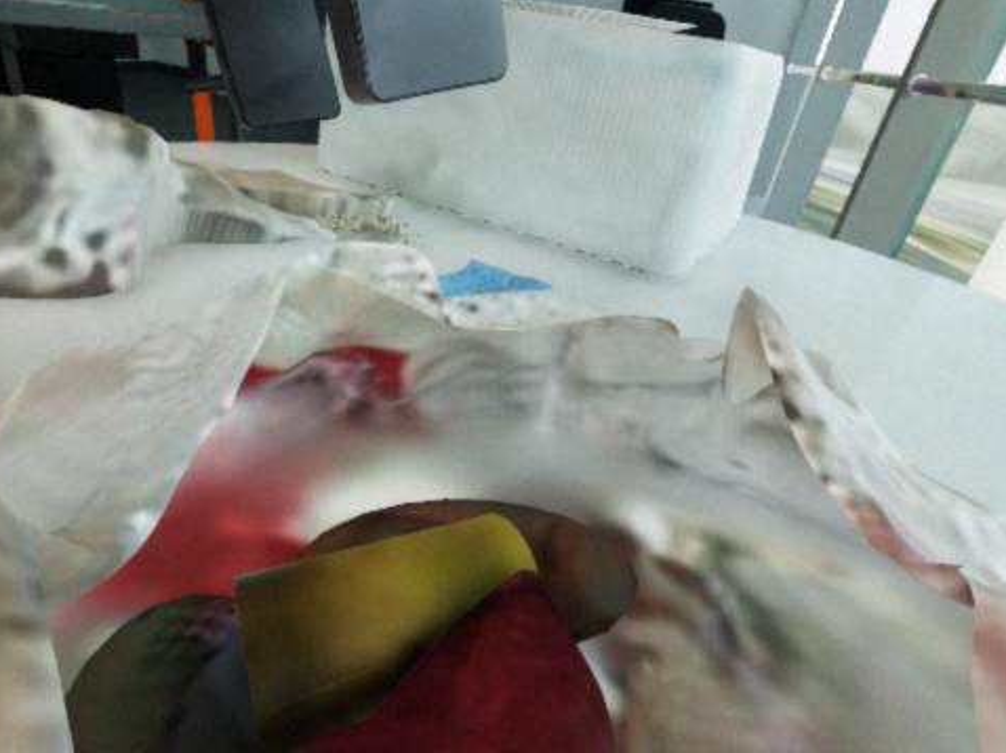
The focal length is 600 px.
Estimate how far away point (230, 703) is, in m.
0.130
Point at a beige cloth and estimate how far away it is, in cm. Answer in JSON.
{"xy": [76, 186], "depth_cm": 30.4}
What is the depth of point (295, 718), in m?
0.110
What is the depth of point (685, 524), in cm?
22.1
